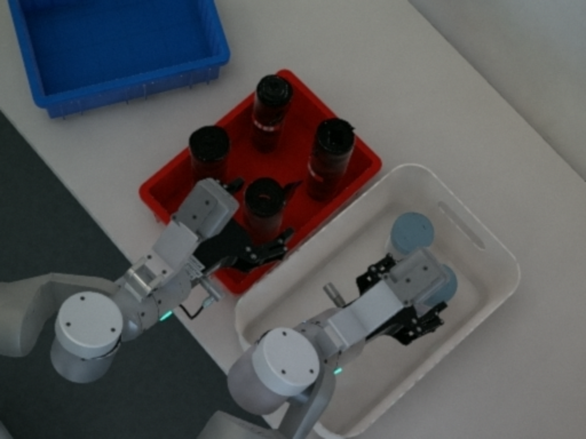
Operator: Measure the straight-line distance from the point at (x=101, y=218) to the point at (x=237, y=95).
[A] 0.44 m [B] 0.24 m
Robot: B
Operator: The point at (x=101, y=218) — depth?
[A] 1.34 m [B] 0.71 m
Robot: A
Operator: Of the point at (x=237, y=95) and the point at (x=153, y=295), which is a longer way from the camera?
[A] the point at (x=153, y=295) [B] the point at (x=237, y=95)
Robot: B
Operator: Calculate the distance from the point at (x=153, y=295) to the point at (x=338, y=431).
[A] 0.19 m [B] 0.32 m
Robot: B
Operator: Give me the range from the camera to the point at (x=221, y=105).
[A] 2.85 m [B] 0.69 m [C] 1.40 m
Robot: C
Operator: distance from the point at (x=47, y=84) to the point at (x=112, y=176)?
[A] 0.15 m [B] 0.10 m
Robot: A
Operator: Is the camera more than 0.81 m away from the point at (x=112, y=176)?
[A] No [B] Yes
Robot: B
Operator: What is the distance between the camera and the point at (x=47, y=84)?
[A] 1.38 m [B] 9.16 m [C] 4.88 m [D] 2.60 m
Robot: A
